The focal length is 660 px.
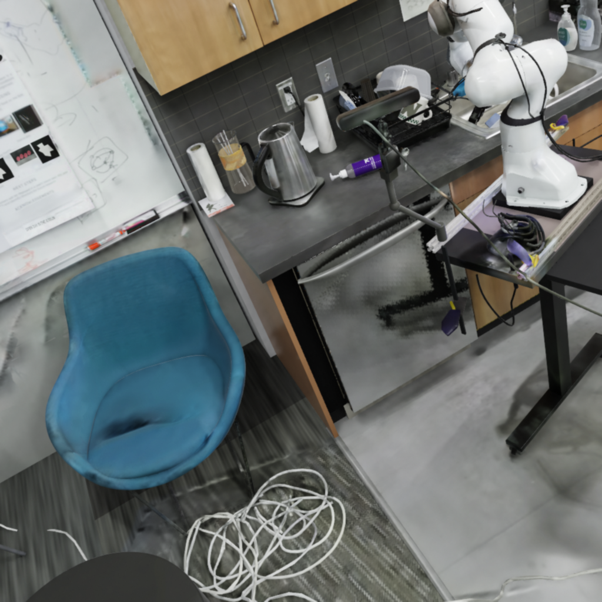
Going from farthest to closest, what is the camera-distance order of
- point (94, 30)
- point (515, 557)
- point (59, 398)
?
point (59, 398)
point (94, 30)
point (515, 557)

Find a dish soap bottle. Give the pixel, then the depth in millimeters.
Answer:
(591,31), 2378 millimeters

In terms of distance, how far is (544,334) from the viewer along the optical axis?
2160 mm

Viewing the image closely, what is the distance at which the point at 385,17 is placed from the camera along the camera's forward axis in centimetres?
242.9

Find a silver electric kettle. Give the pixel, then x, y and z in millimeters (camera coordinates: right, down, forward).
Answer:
(274,139), at (-83, -517, 2121)

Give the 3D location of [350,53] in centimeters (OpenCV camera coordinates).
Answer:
(18.2, -91.0, 244.1)

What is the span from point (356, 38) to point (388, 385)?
1284mm

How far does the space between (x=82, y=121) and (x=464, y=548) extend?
6.257 feet

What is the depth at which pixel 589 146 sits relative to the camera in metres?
2.352

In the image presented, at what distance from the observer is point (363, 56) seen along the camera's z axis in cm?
246.7

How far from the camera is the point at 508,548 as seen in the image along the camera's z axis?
2.048 m

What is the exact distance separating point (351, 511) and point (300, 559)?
9.34 inches

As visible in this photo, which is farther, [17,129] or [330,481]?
[330,481]

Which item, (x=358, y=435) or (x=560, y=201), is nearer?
(x=560, y=201)

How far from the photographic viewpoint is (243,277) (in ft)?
8.604

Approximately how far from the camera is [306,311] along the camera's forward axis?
7.338ft

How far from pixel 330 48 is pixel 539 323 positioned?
1.350 metres

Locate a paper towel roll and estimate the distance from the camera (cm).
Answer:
[310,139], 243.1 cm

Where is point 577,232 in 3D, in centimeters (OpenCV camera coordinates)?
(70.5, -17.5, 169.5)

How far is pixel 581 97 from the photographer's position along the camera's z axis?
220.8 cm

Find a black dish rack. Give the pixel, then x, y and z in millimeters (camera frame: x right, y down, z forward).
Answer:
(450, 98), at (497, -675, 2216)
